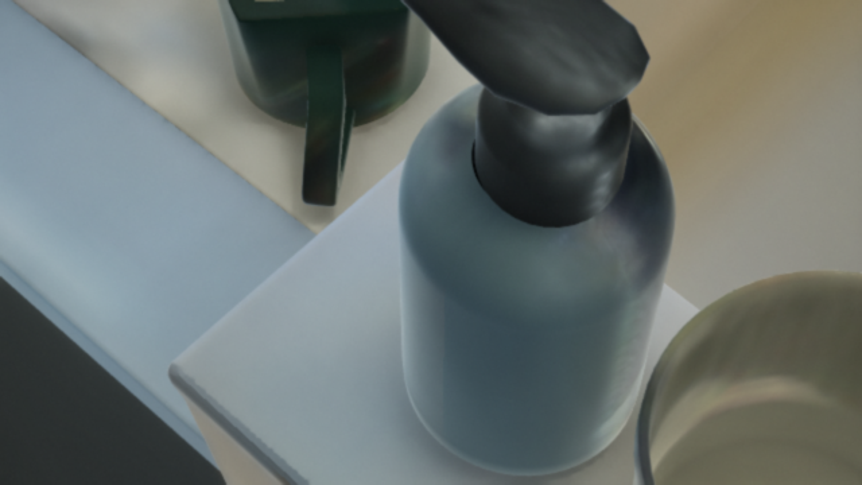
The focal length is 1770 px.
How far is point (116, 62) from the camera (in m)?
0.702
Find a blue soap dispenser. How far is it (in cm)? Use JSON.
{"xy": [559, 360], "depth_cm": 42.1}
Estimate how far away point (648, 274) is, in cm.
40.8
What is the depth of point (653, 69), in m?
0.623
